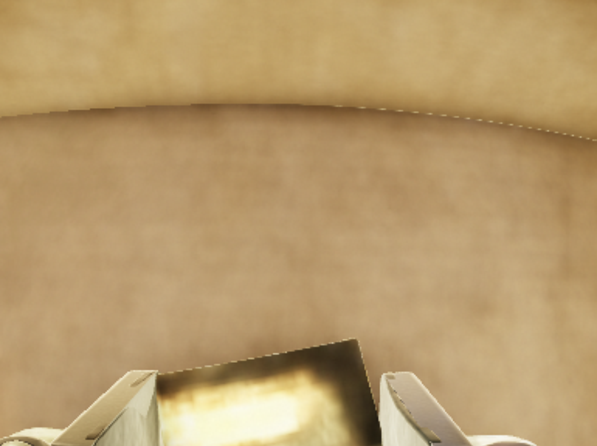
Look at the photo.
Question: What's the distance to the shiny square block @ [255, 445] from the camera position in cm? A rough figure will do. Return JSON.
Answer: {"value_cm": 8}

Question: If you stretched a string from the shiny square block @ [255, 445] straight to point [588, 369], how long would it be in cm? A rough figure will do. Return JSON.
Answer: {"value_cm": 11}

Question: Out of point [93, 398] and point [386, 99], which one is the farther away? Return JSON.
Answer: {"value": "point [386, 99]"}

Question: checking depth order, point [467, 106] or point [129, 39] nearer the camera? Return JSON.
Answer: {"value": "point [129, 39]"}

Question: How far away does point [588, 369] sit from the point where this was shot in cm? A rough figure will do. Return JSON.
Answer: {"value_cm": 12}

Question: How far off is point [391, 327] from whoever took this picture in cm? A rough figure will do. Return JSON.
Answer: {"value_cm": 13}

